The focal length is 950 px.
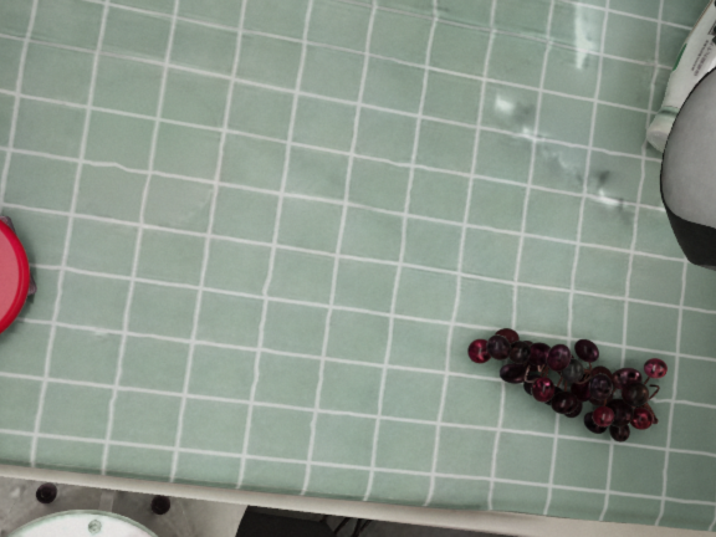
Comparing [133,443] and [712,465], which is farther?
[712,465]

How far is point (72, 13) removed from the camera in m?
0.689

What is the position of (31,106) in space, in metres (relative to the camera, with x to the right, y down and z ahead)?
(-0.229, -0.114, 0.680)

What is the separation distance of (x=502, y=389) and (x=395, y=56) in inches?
10.59

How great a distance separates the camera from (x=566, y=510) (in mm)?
739

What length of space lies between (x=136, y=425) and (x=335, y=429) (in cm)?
14.2

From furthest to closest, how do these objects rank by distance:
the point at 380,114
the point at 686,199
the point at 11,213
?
the point at 380,114 → the point at 11,213 → the point at 686,199

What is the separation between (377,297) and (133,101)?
0.747ft

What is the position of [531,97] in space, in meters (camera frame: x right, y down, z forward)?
(0.137, -0.136, 0.750)

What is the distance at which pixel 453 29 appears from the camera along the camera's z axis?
73.9cm

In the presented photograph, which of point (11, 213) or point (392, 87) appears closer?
point (11, 213)

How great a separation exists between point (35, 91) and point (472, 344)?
0.363 meters

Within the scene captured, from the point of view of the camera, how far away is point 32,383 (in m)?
0.669

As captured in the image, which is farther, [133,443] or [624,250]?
[624,250]

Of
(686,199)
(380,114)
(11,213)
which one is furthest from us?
(380,114)

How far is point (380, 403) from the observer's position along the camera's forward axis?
28.05 inches

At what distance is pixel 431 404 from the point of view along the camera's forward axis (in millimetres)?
719

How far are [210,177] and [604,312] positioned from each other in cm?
32.4

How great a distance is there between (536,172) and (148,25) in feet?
1.027

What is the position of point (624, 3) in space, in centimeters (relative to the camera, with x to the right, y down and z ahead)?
(21.8, -21.7, 77.0)

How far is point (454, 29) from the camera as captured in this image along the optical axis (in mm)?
739

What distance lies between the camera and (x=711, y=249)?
14.33 inches

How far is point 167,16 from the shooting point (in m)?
0.702
